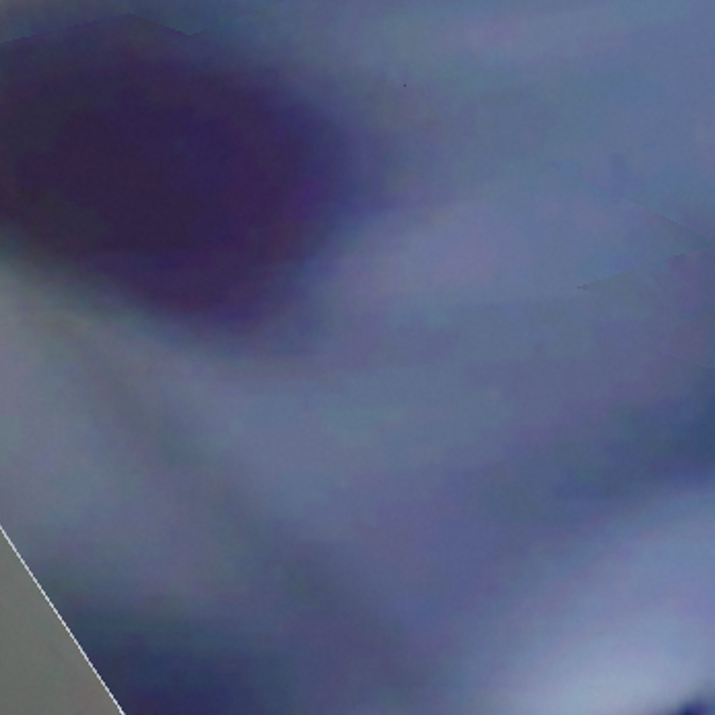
does the camera sit more than 22 cm from the spot at pixel 623,670
Answer yes or no.
yes

depth of the spot at pixel 464,13
approximately 48.2 cm

More than 30 cm between the camera and the spot at pixel 56,66? Answer yes or no.
yes

What's the camera's distance to the spot at pixel 386,172?
approximately 49.5 cm

